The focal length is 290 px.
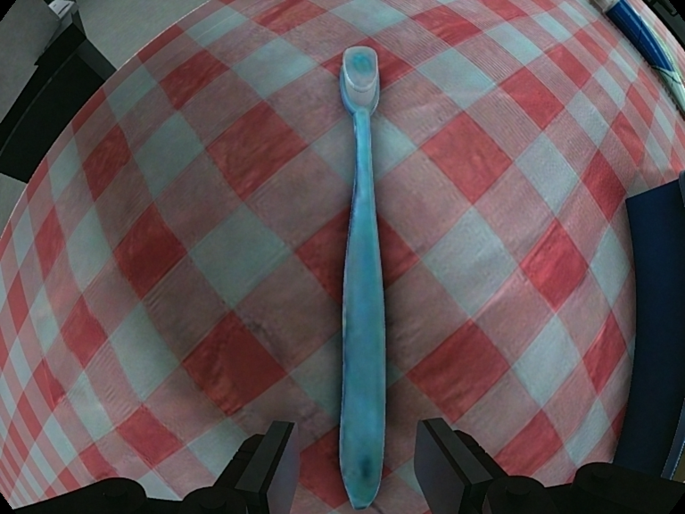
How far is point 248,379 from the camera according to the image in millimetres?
93

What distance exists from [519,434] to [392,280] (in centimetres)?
8.9

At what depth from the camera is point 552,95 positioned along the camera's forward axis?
0.107 meters

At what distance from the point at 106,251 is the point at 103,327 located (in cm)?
3.4

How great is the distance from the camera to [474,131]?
0.339 feet

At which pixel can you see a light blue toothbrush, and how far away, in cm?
(355, 473), 8.2 cm

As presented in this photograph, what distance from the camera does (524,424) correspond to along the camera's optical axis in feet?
0.293

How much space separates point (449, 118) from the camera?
0.104m

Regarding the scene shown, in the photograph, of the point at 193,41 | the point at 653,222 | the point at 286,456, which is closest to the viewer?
the point at 286,456

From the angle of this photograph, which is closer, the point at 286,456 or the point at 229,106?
the point at 286,456

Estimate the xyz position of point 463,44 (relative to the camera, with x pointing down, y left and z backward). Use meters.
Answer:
(-0.110, -0.062, -0.110)

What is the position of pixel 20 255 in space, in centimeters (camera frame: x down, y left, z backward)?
(-0.1, 20.7, -9.9)

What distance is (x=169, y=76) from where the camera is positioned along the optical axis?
0.358ft

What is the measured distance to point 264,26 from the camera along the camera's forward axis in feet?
0.367

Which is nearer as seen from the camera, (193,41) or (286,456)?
(286,456)

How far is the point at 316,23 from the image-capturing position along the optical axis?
0.111 m

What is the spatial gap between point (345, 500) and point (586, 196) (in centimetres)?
17.3

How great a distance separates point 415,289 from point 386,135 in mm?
59
